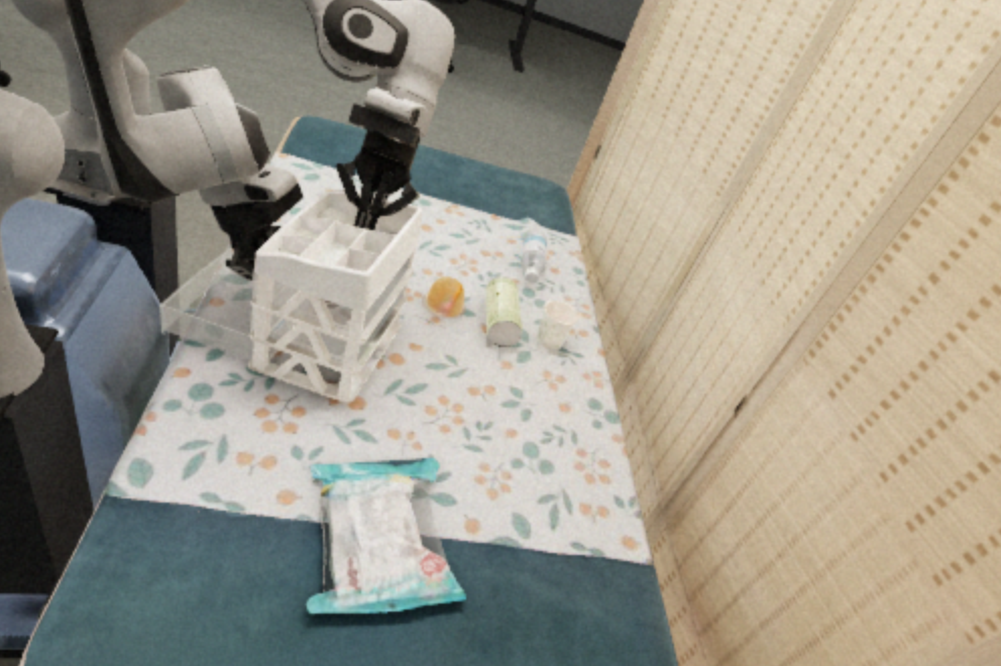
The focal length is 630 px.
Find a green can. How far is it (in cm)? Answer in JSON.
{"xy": [501, 311], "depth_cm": 117.0}
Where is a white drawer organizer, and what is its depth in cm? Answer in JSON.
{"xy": [325, 299], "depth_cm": 84.9}
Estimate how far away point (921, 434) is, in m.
0.852
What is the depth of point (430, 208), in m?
1.471
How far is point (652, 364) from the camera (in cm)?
159.9
